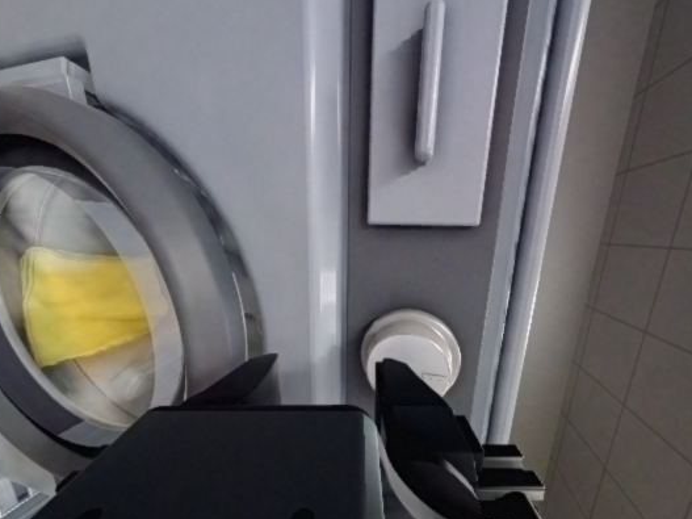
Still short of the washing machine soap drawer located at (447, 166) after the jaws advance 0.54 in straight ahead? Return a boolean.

true

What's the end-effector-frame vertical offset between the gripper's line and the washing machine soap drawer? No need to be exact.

3 in up

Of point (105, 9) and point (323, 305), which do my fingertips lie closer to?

point (323, 305)

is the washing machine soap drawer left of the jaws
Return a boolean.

false

